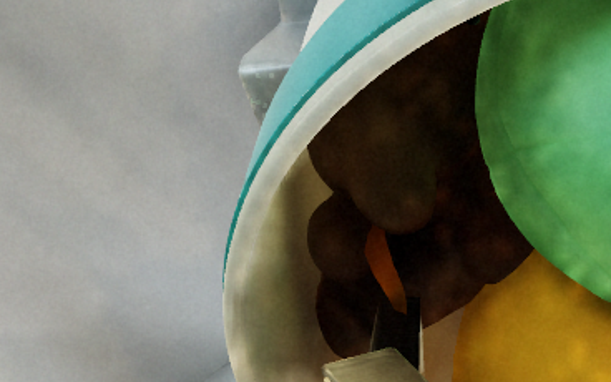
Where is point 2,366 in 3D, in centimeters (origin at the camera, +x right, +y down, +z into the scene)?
(-7.9, 4.6, 28.8)

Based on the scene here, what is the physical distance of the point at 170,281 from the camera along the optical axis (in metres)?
0.258

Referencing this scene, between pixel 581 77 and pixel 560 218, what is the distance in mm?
23

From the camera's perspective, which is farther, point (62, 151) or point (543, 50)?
point (62, 151)

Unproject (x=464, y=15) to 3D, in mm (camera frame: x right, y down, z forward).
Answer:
(16, -17, 105)

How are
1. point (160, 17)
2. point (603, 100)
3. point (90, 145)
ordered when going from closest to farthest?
point (603, 100) < point (160, 17) < point (90, 145)

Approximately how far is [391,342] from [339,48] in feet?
0.150

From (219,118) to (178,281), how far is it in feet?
0.167

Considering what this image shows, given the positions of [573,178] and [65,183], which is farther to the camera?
[65,183]

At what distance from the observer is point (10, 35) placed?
0.220 metres

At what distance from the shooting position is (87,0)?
8.34 inches

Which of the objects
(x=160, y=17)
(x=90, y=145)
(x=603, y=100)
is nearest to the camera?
(x=603, y=100)

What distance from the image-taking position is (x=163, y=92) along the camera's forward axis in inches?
8.78

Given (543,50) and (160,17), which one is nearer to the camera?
(543,50)

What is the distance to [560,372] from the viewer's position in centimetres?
14.4

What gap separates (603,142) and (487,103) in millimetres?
23

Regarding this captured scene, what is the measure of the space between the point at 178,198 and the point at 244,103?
0.032 metres

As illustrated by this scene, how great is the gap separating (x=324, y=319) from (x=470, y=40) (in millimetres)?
48

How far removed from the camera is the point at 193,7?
8.23 inches

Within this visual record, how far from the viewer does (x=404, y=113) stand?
151 mm

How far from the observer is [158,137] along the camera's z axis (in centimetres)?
23.1

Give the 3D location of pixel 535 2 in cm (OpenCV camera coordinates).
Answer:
(2.6, -2.2, 12.1)

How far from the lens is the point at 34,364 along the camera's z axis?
286mm
